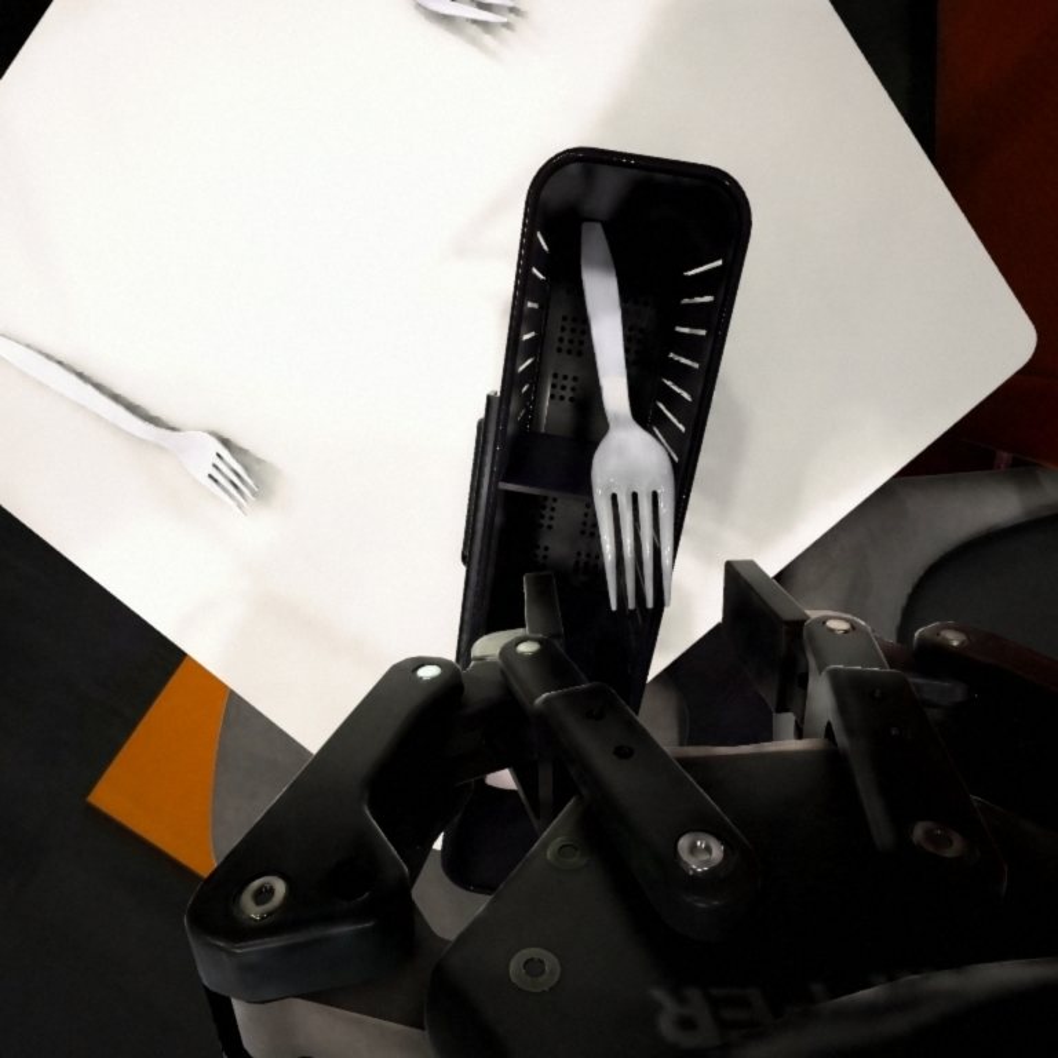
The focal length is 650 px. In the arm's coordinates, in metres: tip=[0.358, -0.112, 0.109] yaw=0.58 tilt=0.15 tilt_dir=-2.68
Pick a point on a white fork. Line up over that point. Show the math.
White fork: at (626, 460)
Going straight down, the gripper lands at: (629, 558)
Offset right in the image ≈ 0.000 m
Offset up in the image ≈ 0.027 m
Image right, in the arm's axes = (cos(yaw), sin(yaw)) = (cos(0.58), sin(0.58)) = (0.836, 0.548)
Image up, in the arm's axes = (-sin(yaw), cos(yaw)) = (-0.548, 0.836)
Move = offset right · image right + offset up · image up = 0.000 · (0.836, 0.548) + 0.027 · (-0.548, 0.836) = (-0.015, 0.023) m
Target = tip + move = (0.358, -0.112) + (-0.015, 0.023) = (0.343, -0.089) m
Length of the move = √((-0.015)² + 0.023²) = 0.027 m
Lined up to begin with (within 0.02 m)? 0.027 ≥ 0.02, so no
